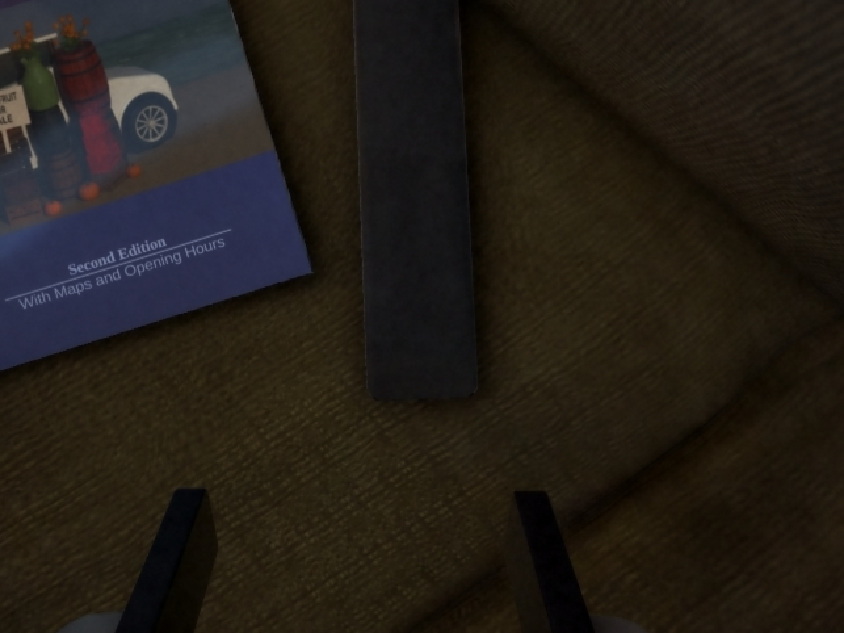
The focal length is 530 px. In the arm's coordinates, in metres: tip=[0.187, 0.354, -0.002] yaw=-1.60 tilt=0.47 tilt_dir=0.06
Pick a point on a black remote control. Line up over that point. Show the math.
Black remote control: at (398, 286)
Where the gripper would land: (378, 401)
Error right in the image ≈ 0.008 m
Error up in the image ≈ 0.048 m
Image right, in the arm's axes = (cos(yaw), sin(yaw)) = (cos(-1.60), sin(-1.60)) = (-0.029, -1.000)
Image up, in the arm's axes = (-sin(yaw), cos(yaw)) = (1.000, -0.029)
Move = error right × image right + error up × image up = 0.008 × (-0.029, -1.000) + 0.048 × (1.000, -0.029) = (0.048, -0.009) m
New position = tip + move = (0.187, 0.354) + (0.048, -0.009) = (0.235, 0.345) m
Length of the move = √(0.048² + (-0.009)²) = 0.049 m
Lined up already (within 0.02 m)? 0.049 ≥ 0.02, so no
